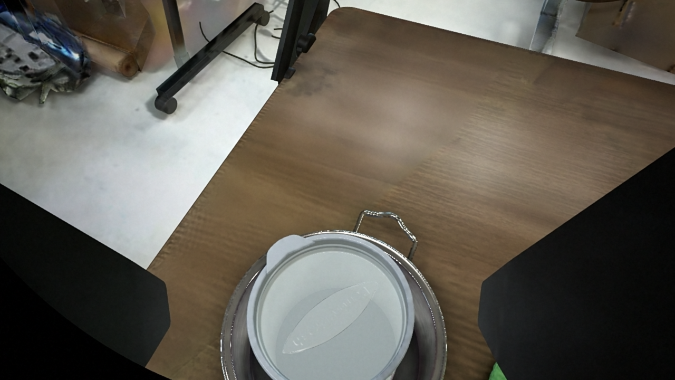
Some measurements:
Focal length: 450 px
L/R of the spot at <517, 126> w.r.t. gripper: right
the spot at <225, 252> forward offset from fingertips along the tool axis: 13.6cm
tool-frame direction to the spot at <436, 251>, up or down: down
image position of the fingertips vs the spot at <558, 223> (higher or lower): lower
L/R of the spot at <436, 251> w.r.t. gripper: right
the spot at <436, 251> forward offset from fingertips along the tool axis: 13.6cm
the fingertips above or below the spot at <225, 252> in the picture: below
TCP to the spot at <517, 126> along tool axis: 21.2cm
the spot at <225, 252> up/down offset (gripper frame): 5.2cm down
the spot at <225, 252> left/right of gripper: left
